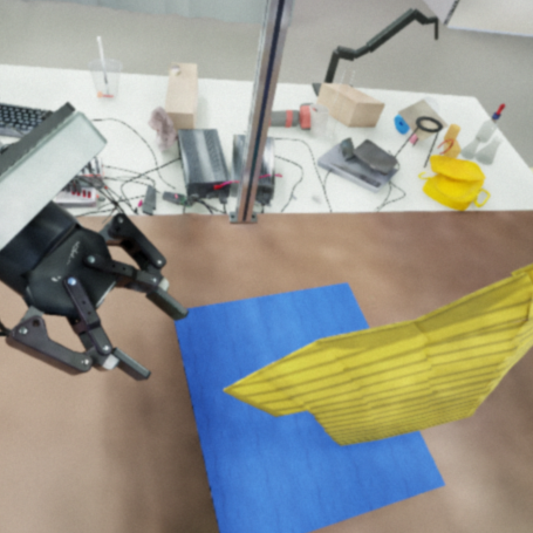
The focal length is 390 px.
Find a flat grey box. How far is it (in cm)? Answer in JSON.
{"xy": [349, 172], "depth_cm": 125.9}
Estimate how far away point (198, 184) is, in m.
1.085
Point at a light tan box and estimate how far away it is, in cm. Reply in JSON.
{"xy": [182, 101], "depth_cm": 120.6}
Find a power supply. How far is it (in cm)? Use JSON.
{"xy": [209, 166], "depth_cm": 112.0}
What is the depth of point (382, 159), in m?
1.304
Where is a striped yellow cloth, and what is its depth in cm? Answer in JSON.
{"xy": [350, 382], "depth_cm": 43.0}
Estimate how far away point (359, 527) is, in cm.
73.5
